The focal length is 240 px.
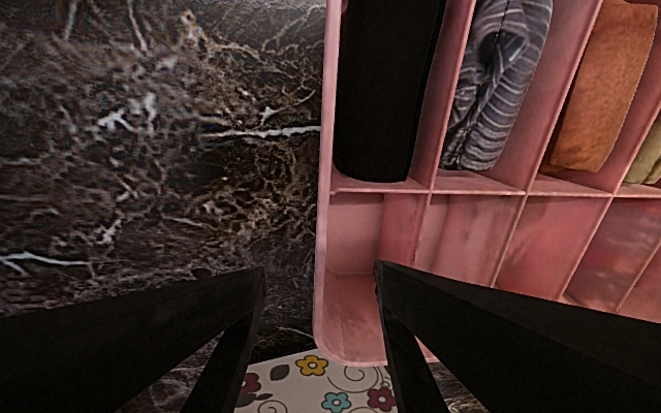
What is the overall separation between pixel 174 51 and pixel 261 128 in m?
0.069

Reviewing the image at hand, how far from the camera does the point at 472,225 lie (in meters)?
0.183

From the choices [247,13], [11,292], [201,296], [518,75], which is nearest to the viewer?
[201,296]

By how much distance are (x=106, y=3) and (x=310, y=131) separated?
138mm

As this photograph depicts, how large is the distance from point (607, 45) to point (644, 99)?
0.142ft

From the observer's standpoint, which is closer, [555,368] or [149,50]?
[555,368]

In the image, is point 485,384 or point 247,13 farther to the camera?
point 247,13

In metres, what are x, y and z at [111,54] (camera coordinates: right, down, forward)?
(-0.137, -0.095, 0.149)

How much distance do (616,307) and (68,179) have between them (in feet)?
1.409

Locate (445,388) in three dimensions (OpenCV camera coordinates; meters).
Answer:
(0.155, 0.246, 0.323)

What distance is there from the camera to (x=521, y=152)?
0.144m

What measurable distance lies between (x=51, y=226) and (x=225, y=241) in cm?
12.9

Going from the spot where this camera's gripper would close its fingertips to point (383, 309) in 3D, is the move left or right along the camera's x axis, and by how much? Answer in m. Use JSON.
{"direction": "right", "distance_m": 0.017}

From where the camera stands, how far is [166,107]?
164mm

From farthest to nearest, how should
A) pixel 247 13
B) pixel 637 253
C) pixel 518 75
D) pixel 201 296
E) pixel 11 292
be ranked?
pixel 11 292
pixel 637 253
pixel 247 13
pixel 518 75
pixel 201 296

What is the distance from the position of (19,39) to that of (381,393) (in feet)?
1.442

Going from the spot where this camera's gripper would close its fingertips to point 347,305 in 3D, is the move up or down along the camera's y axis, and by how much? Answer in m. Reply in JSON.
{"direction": "down", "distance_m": 0.057}

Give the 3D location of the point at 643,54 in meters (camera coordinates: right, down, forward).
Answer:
(0.161, -0.078, 0.123)

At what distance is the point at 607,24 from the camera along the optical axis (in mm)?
120

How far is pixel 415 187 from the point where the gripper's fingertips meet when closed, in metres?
0.087

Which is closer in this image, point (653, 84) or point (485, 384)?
point (485, 384)

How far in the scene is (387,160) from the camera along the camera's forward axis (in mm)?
134

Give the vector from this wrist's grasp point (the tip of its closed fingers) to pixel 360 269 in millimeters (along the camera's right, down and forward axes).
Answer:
(33, 36, 155)

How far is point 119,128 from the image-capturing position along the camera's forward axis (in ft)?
0.542

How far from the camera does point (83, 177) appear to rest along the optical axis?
175 mm

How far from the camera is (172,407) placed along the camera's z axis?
0.278m

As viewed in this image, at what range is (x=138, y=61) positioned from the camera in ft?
0.500
